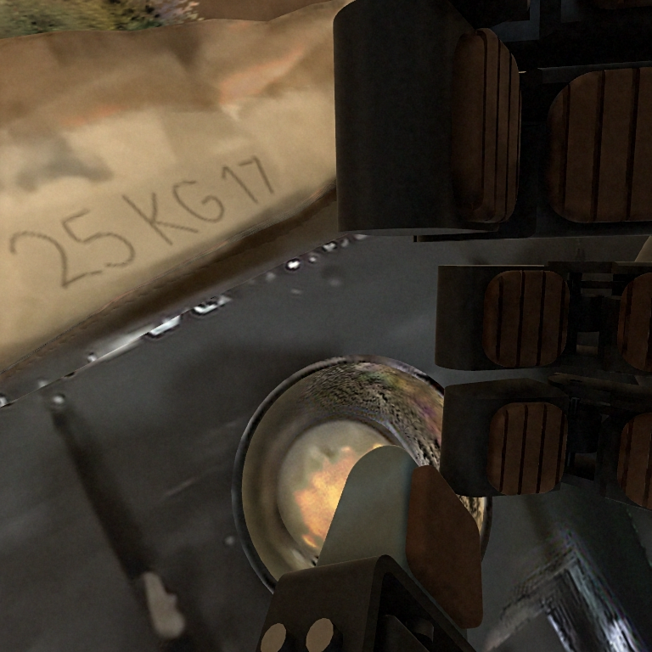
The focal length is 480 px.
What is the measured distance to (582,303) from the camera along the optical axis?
3.74 inches

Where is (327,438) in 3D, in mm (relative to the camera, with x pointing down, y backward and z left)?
(52, -221, -1)

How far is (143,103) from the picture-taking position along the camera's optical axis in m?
0.221

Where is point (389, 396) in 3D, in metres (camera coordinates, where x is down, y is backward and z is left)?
(0.033, -0.221, -0.029)

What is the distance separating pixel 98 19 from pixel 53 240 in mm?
98

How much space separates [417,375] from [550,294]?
4.60 inches

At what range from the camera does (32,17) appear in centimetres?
19.6

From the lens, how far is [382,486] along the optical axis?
7.8 centimetres

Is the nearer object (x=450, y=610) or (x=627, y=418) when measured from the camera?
(x=450, y=610)

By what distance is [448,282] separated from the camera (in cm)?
8.8

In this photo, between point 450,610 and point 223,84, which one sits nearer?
point 450,610

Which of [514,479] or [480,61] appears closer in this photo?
[480,61]

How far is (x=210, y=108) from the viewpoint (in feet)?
0.762

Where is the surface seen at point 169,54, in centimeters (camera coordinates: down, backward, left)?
(-12.8, -22.5, 7.4)

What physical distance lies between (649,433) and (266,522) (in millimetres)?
152

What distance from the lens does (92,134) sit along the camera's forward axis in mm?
215

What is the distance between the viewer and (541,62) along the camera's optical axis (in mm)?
67

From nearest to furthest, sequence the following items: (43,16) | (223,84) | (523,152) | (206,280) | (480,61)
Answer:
1. (480,61)
2. (523,152)
3. (43,16)
4. (223,84)
5. (206,280)

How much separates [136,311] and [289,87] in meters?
0.147

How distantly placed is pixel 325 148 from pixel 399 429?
0.162 m

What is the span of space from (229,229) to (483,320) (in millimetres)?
197

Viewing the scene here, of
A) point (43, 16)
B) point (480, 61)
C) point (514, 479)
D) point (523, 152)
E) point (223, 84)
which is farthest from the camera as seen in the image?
point (223, 84)

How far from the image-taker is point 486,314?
8.6 centimetres
